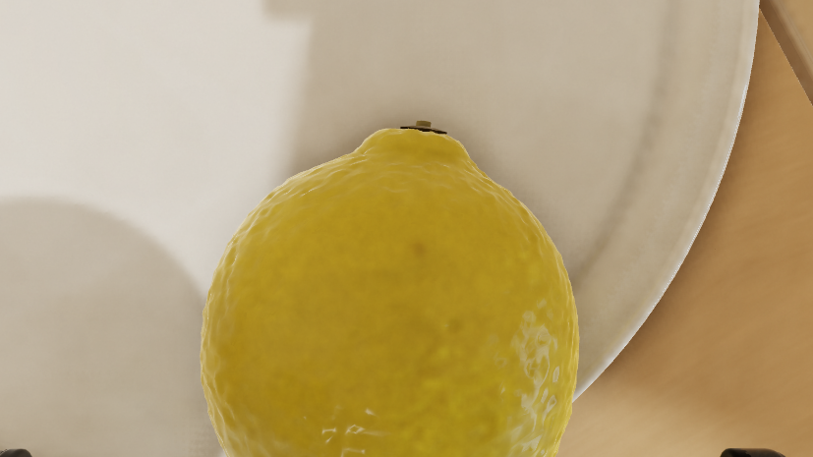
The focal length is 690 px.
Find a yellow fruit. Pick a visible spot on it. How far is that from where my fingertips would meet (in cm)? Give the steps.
Where the fingertips would meet: pixel (376, 410), depth ≈ 10.2 cm
Yellow fruit: pixel (464, 374), depth ≈ 9.9 cm
Ahead = object depth - fingertip depth = 9.9 - 10.2 = -0.3 cm
Right of the fingertips ≈ 1.3 cm
Down from the fingertips ≈ -0.6 cm
Distance = √(ahead² + right² + down²) = √((-0.3)² + 1.3² + (-0.6)²) = 1.5 cm
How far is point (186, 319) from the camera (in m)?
0.169
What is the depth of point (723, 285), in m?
0.177
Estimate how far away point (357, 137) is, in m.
0.166
